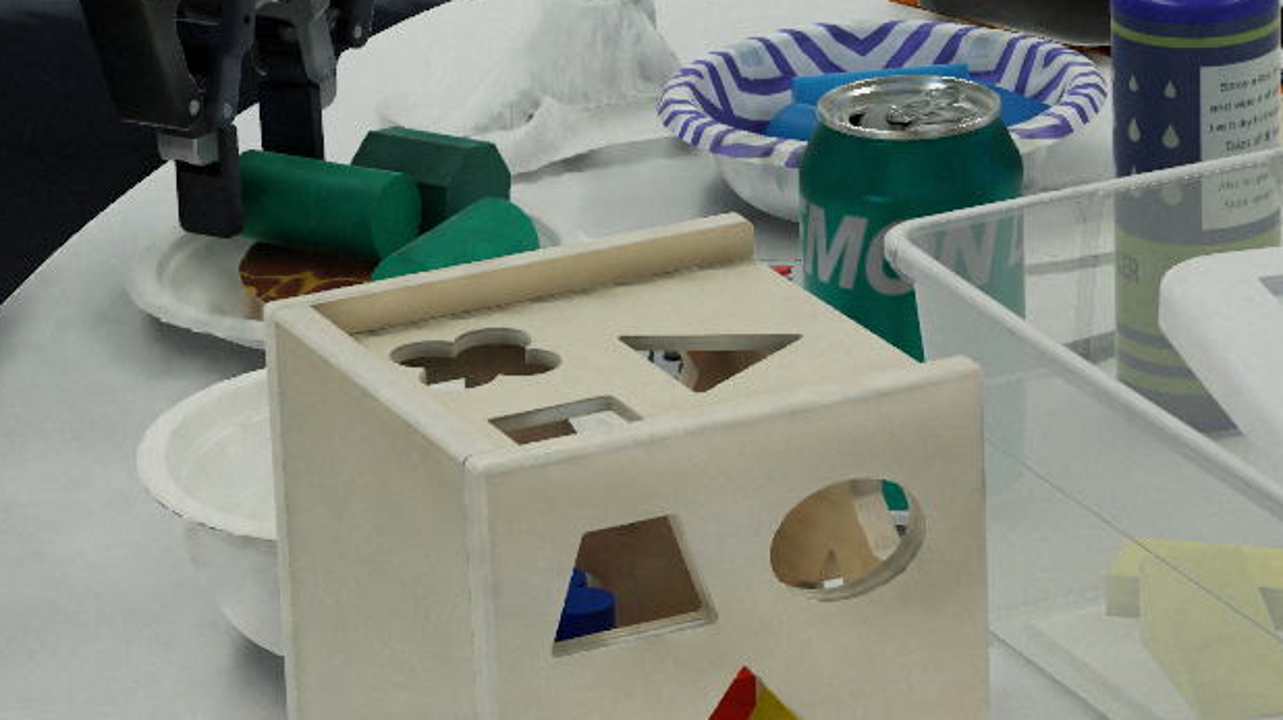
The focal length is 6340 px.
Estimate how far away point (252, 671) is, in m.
1.78
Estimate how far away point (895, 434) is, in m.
1.58
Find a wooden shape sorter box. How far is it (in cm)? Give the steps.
Pixel: (667, 501)
Edges: (271, 465), (985, 465)
Apparent size = 985 - 271 = 714 px
Real size ≈ 19.1 cm
Depth = focal length × real size / apparent size = 6340 × 19.1 / 714 = 169.6 cm
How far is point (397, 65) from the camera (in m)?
2.31
